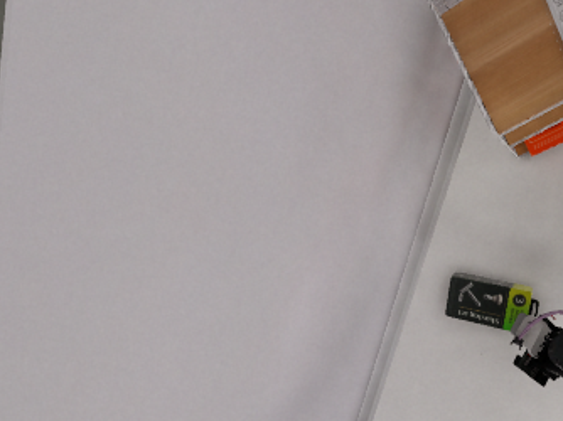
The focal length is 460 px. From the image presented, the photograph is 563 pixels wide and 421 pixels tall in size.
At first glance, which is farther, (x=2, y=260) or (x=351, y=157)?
(x=351, y=157)

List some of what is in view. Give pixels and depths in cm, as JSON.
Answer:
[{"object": "shelf board", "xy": [509, 34], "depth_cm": 57.6}]

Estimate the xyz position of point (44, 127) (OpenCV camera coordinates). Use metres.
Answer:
(-0.124, -0.044, 0.299)

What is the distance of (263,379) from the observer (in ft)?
2.078

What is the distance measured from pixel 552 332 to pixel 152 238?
2.300 feet

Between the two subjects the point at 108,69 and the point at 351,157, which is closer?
the point at 108,69

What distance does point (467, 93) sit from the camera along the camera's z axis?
100.5 cm

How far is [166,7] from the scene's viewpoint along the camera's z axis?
0.336 metres

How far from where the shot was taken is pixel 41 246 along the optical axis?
319 mm

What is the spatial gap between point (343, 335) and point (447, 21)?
574 mm

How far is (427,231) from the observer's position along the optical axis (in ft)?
3.512

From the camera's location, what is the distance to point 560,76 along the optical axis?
1.776 feet

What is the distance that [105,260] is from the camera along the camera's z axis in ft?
1.180

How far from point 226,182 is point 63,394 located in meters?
0.206

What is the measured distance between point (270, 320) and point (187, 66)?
0.341m

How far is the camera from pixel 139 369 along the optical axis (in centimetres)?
42.3

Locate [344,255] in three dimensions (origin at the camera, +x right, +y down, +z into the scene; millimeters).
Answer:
(114, 75, 738)
